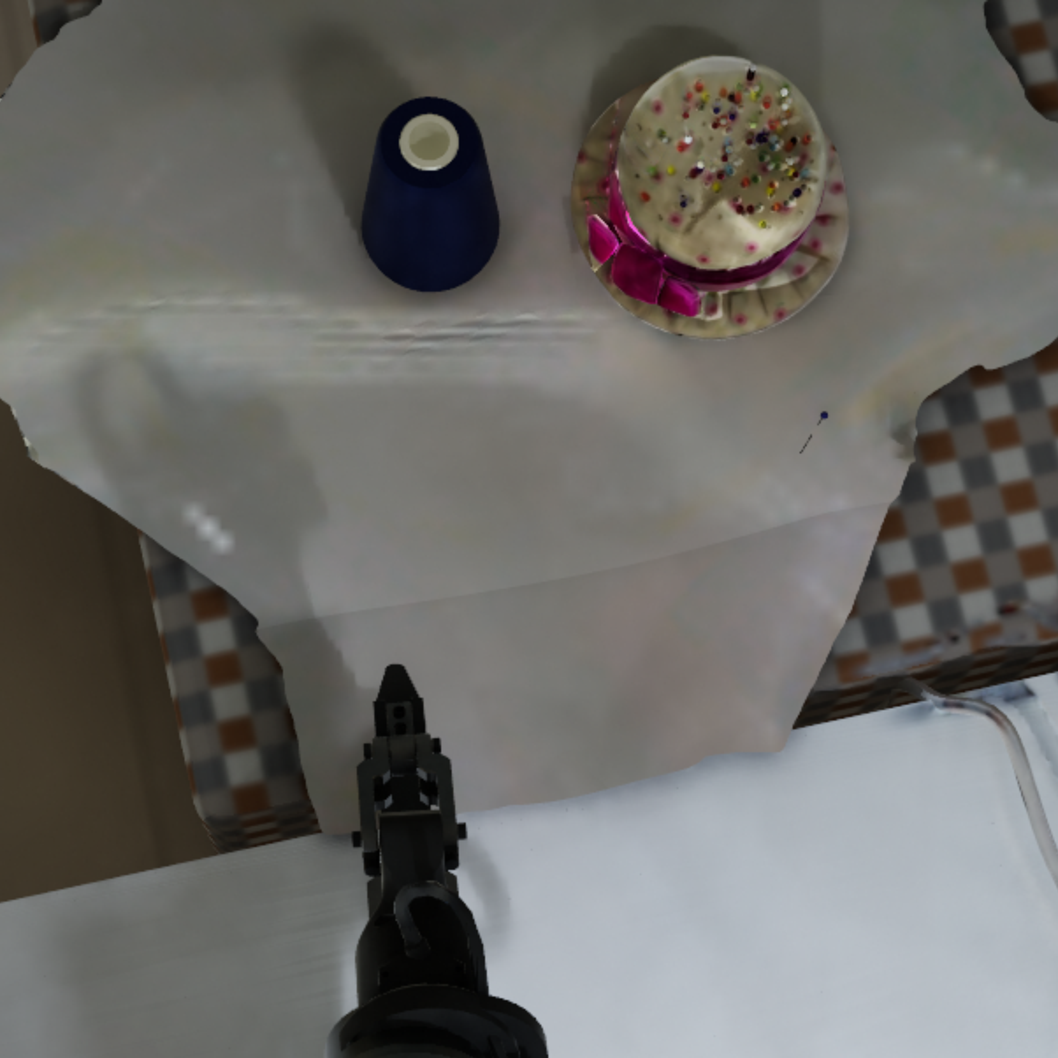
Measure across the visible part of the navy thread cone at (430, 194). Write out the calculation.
True size ≈ 5.4 cm
Edges: (365, 194), (493, 194)
Apparent size = 493 - 365 = 128 px
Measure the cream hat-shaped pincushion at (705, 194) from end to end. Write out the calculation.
True size ≈ 12.0 cm
Edges: (649, 81), (772, 326)
Apparent size = √((772 - 649)² + (326 - 81)²) = 274 px
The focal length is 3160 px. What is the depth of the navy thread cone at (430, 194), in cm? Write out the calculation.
Distance from the camera = focal length × true size / apparent size = 3160 × 5.4 / 128 = 133.3 cm
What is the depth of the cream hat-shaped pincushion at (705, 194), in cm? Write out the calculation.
Distance from the camera = focal length × true size / apparent size = 3160 × 12.0 / 274 = 138.4 cm
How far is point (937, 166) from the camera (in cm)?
140.3
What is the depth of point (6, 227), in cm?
139.9
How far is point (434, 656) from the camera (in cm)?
137.8
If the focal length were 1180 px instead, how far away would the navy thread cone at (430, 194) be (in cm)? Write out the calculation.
Distance from the camera = focal length × true size / apparent size = 1180 × 5.4 / 128 = 49.8 cm
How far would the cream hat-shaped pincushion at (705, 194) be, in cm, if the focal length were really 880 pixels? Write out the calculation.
Distance from the camera = focal length × true size / apparent size = 880 × 12.0 / 274 = 38.5 cm
